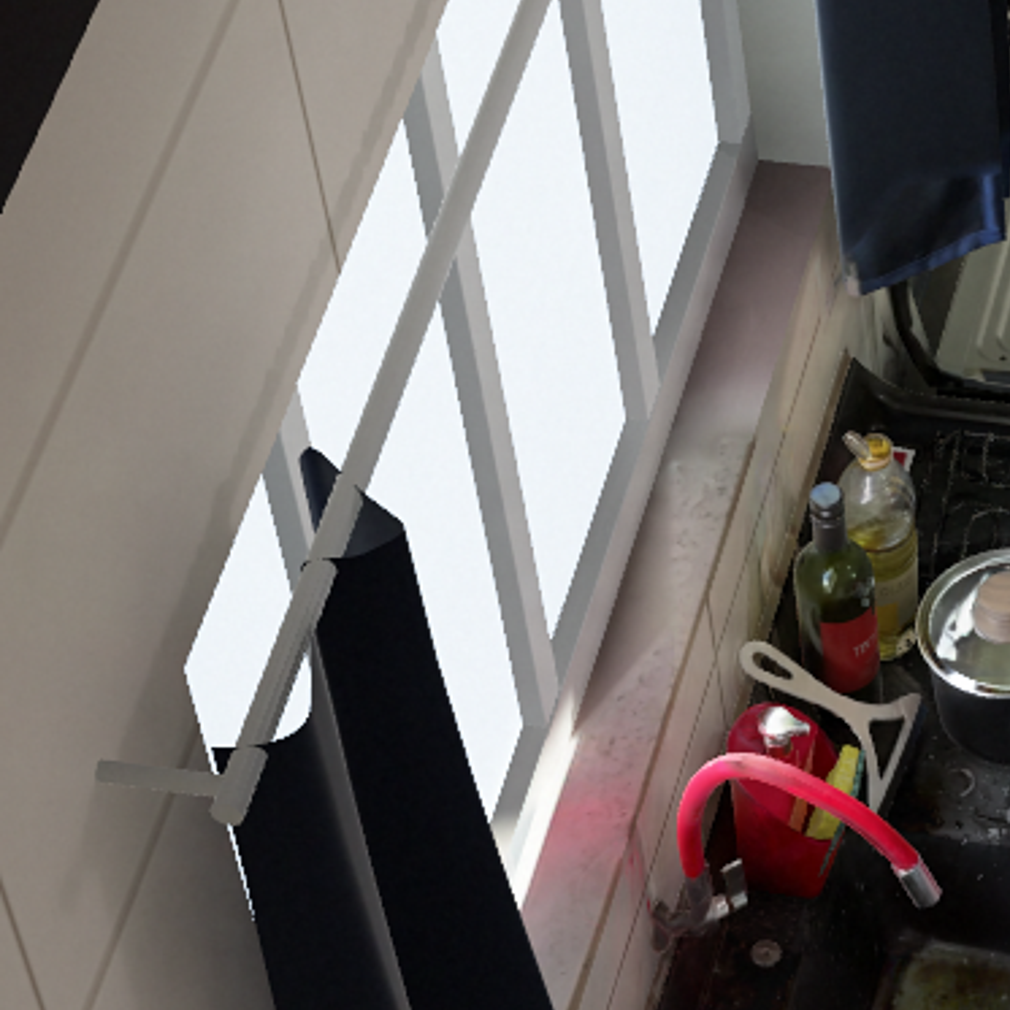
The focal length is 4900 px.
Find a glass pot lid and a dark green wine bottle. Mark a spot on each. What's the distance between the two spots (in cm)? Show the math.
Glass pot lid: at (1003, 618), depth ≈ 448.6 cm
Dark green wine bottle: at (843, 621), depth ≈ 449.0 cm
Gap in the image plane ≈ 14.6 cm
Depth gap = 449.0 − 448.6 = 0.4 cm
Total distance = √(gap in the image plane² + depth gap²) = √(14.6² + 0.4²) = 14.6 cm
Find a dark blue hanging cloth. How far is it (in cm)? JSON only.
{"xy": [369, 800], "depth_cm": 313.3}
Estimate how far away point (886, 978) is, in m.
4.564
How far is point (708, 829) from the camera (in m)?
4.451
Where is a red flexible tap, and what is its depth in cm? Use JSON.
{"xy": [737, 767], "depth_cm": 409.3}
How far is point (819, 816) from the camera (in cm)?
444.1
